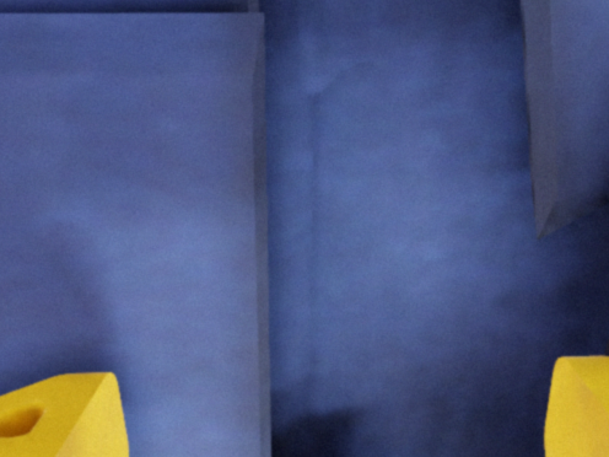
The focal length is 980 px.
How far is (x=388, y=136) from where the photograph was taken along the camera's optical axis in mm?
110

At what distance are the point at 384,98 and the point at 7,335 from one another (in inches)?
1.83

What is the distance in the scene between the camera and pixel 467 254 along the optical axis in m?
0.123

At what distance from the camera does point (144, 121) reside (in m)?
0.090

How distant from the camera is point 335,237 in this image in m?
0.117

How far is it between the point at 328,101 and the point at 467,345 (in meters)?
0.044

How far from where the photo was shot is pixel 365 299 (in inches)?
4.87

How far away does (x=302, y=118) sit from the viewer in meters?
0.107

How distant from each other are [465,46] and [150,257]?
0.041 meters

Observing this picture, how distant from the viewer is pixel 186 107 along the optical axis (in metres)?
0.089

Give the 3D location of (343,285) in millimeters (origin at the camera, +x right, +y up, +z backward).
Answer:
(5, -7, -122)

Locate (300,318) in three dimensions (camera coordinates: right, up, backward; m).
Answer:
(0.000, -0.011, -0.124)

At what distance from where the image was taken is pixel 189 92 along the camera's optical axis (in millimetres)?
88

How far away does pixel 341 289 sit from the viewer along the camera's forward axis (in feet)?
0.400

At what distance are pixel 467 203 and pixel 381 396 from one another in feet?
0.105

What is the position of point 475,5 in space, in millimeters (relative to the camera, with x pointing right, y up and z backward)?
(18, 24, -102)
